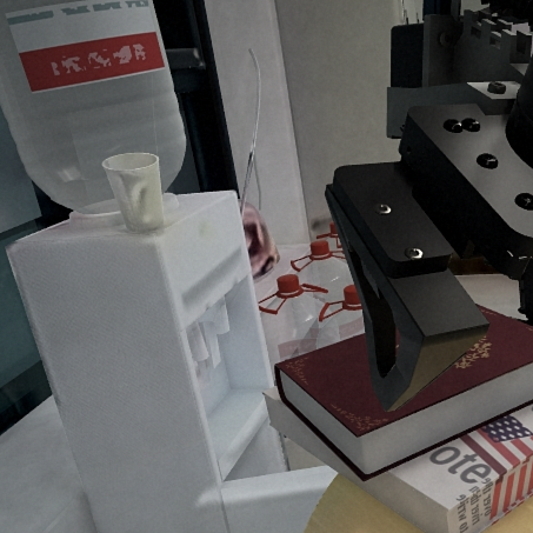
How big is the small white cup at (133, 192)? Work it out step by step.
Actual span ≈ 12.0 cm
Edges: (129, 153), (137, 231)
Apparent span = √((137 - 129)² + (231 - 153)²) = 78 px
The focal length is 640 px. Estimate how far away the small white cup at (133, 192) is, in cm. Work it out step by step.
Distance from the camera = focal length · actual span / apparent span = 640 · 12.0 / 78 = 98.5 cm
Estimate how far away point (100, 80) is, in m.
0.909
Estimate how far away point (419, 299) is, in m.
0.168
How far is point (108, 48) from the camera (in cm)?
90.6
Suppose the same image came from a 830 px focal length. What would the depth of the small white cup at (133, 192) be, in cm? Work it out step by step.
Distance from the camera = focal length · actual span / apparent span = 830 · 12.0 / 78 = 127.7 cm
